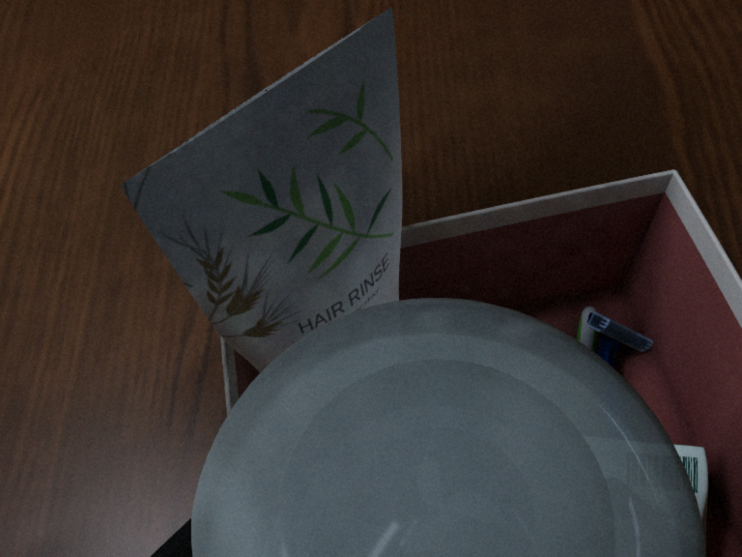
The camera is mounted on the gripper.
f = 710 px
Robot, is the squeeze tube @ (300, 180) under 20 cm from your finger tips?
Yes
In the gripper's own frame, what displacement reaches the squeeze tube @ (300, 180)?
Left by 3.0 cm; up by 1.4 cm; forward by 9.8 cm
